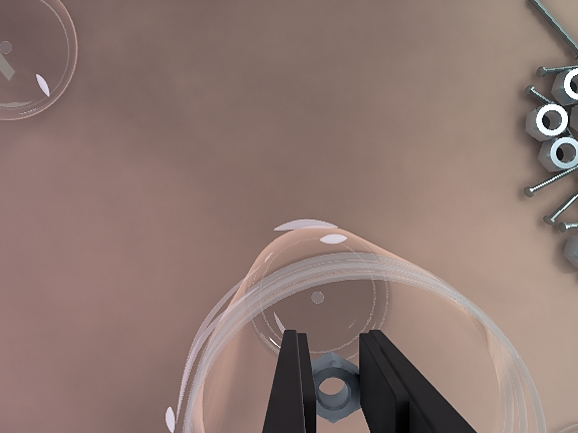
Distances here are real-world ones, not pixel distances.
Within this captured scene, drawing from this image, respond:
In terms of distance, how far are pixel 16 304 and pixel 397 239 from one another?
0.225 meters

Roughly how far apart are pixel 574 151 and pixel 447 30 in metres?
0.096

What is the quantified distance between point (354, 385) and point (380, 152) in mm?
137

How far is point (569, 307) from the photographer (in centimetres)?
22.2

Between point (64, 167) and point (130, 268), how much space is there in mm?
69

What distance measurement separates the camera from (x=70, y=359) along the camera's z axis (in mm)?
224

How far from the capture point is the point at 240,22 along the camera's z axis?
0.710 ft

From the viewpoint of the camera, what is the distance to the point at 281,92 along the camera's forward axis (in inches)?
8.58

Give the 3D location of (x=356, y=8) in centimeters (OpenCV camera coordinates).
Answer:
(3.8, -11.7, 21.6)

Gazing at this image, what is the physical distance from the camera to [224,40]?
217mm

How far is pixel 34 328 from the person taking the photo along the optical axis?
22.3 cm

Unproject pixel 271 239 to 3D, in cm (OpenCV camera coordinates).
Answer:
(-1.0, 1.3, 22.1)

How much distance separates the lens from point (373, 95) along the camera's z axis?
0.218 m

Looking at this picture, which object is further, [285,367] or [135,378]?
[135,378]

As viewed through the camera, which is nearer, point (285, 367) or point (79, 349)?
point (285, 367)

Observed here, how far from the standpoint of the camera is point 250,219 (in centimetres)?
22.0
